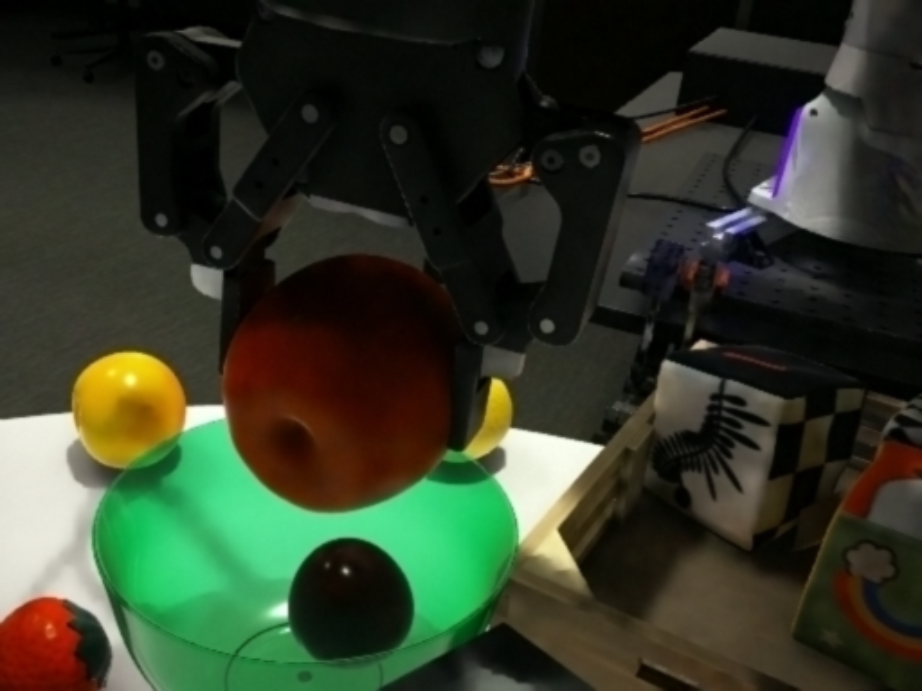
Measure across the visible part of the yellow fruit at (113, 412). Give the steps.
Physical size ≈ 5.6 cm
Opposite edges: (79, 434), (174, 374)
Size in pixels = √((174 − 79)² + (434 − 374)²) = 112 px
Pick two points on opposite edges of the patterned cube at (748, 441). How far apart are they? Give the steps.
Physical size ≈ 10.8 cm
Opposite edges: (724, 541), (772, 349)
Size in pixels = √((772 − 724)² + (541 − 349)²) = 198 px
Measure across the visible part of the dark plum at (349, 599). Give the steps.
Physical size ≈ 5.0 cm
Opposite edges: (288, 599), (413, 599)
Size in pixels = 413 − 288 = 125 px
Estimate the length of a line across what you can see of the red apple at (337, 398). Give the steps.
Physical size ≈ 7.7 cm
Opposite edges: (323, 512), (355, 253)
Size in pixels = √((355 − 323)² + (512 − 253)²) = 261 px
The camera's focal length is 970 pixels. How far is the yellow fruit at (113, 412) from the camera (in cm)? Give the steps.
Depth = focal length × physical size / size in pixels = 970 × 5.6 / 112 = 48.5 cm
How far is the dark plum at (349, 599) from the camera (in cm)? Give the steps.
Depth = focal length × physical size / size in pixels = 970 × 5.0 / 125 = 38.8 cm
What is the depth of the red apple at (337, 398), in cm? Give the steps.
Depth = focal length × physical size / size in pixels = 970 × 7.7 / 261 = 28.6 cm
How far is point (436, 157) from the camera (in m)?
0.25
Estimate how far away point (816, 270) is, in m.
0.79
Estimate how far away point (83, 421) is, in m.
0.49
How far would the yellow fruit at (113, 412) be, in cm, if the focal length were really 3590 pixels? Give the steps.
Depth = focal length × physical size / size in pixels = 3590 × 5.6 / 112 = 179.5 cm
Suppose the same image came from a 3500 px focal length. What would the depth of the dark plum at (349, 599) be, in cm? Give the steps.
Depth = focal length × physical size / size in pixels = 3500 × 5.0 / 125 = 140.0 cm
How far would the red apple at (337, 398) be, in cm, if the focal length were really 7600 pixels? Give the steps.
Depth = focal length × physical size / size in pixels = 7600 × 7.7 / 261 = 224.2 cm
